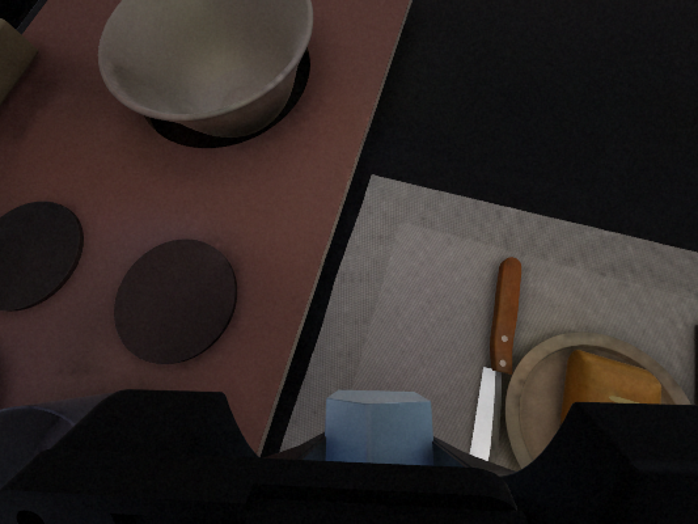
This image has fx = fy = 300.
Measured from the camera, the knife at (507, 321) is 24.1 centimetres away.
The spot at (109, 165) sits 28.1 centimetres from the camera.
The straight-line distance between the spot at (612, 112) and the knife at (507, 321) is 24.8 centimetres.
Checking the spot at (489, 140) against the spot at (313, 280), the one with less depth is the spot at (313, 280).
From the camera's viewpoint, the farther of the spot at (627, 328) and the spot at (612, 112) is the spot at (612, 112).
The Euclidean distance from the spot at (466, 258) to the spot at (392, 123) measures 16.2 centimetres.
The depth of the spot at (392, 123) is 31.9 centimetres.
From the lens, the spot at (466, 258) is about 27.1 centimetres away.
